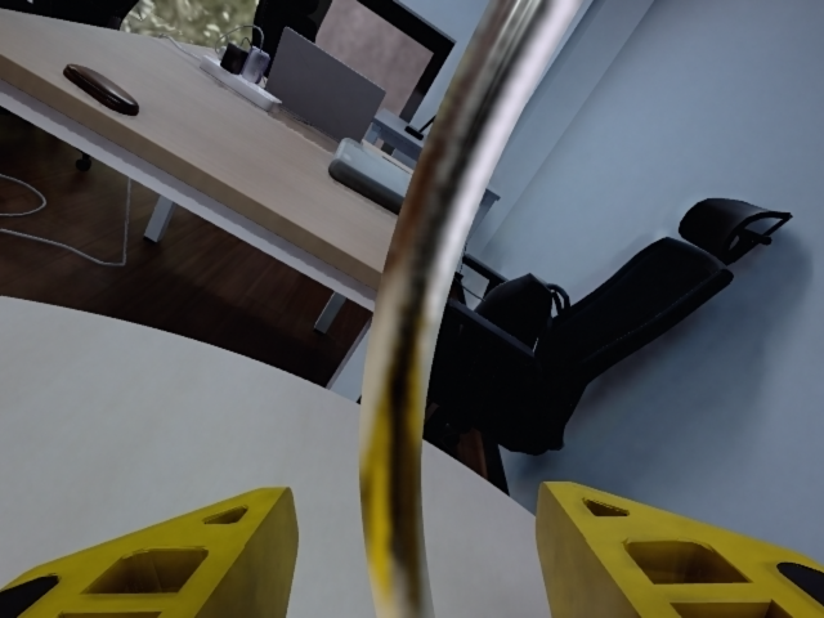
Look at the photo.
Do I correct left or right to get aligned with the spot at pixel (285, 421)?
Left
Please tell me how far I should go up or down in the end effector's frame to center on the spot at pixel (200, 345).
Down 136 millimetres
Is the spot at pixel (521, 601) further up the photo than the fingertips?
No
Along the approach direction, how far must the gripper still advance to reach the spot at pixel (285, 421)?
Approximately 258 millimetres
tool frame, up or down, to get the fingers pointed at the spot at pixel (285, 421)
Down
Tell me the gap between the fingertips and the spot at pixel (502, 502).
Approximately 416 millimetres
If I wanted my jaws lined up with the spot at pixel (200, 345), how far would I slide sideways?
Left 171 millimetres
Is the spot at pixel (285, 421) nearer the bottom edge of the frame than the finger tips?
No
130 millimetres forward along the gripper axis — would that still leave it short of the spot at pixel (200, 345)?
Yes
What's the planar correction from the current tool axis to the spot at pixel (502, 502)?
Right 82 millimetres; down 292 millimetres
